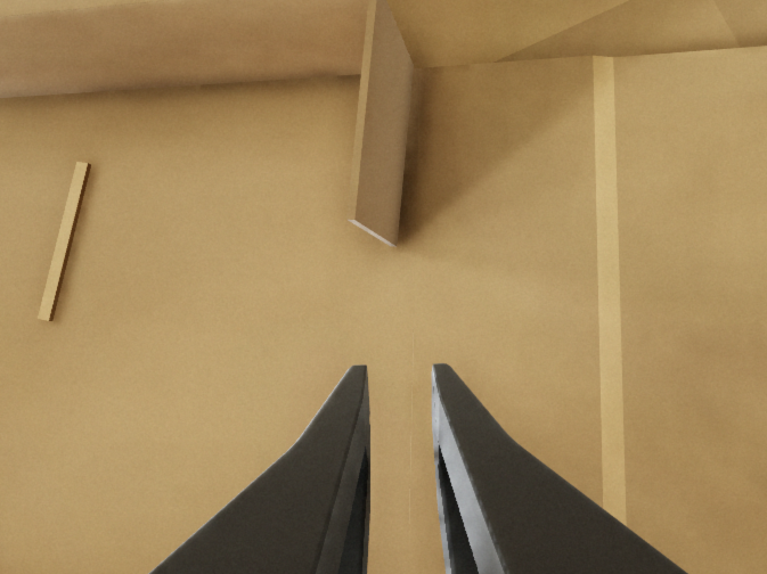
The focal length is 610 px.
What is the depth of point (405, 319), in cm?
16.8
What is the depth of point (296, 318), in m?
0.174
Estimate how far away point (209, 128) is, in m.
0.189
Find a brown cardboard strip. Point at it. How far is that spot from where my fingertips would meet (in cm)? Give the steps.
Where the fingertips would meet: pixel (400, 390), depth ≈ 11.6 cm
Brown cardboard strip: pixel (49, 295), depth ≈ 19.0 cm
Ahead = object depth - fingertip depth = 19.0 - 11.6 = 7.4 cm
Right of the fingertips ≈ -10.9 cm
Down from the fingertips ≈ -1.3 cm
Distance = sqrt(ahead^2 + right^2 + down^2) = sqrt(7.4^2 + (-10.9)^2 + (-1.3)^2) = 13.2 cm
